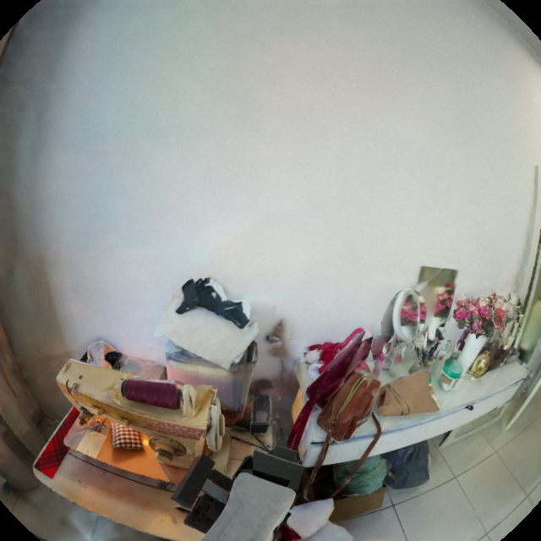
Find the depth of the white furniture at 412,437.
=> approximately 0.523 m
Estimate the distance between the camera and the cream cloth at 197,333.
=> approximately 0.531 m
Depth check: is the gold bottle at 486,357 in front of the brown leather handbag at 340,412 from the camera's point of view?
=> no
